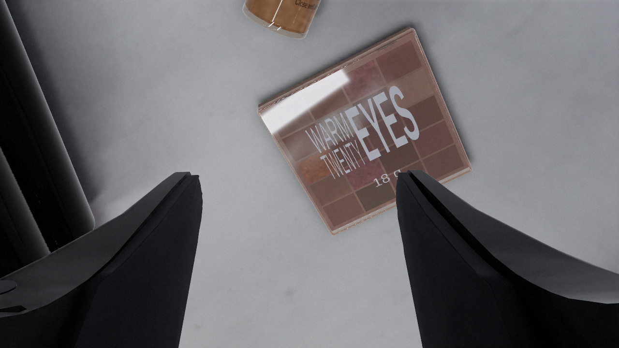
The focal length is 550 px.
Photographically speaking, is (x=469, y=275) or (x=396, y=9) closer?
(x=469, y=275)

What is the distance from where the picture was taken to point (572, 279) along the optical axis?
79 millimetres

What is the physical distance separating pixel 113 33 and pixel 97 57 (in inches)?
0.72

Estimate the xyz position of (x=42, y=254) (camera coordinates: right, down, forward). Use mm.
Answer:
(-132, 40, 273)

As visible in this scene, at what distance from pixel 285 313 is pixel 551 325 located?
0.369 meters

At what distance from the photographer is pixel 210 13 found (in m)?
0.316

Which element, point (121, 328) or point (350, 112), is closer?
point (121, 328)

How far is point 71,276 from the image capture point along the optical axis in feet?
0.275

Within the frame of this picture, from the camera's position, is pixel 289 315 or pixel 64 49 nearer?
pixel 64 49

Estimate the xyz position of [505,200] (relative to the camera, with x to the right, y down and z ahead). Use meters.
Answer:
(0.140, 0.019, 0.395)

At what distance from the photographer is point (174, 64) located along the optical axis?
328 millimetres

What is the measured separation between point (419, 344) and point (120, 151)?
0.923 ft

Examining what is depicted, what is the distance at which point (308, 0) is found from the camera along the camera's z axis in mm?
284

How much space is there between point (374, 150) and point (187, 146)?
0.120 metres

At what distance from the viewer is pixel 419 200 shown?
126mm

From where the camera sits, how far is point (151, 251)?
0.108 metres

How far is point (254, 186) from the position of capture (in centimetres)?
37.2
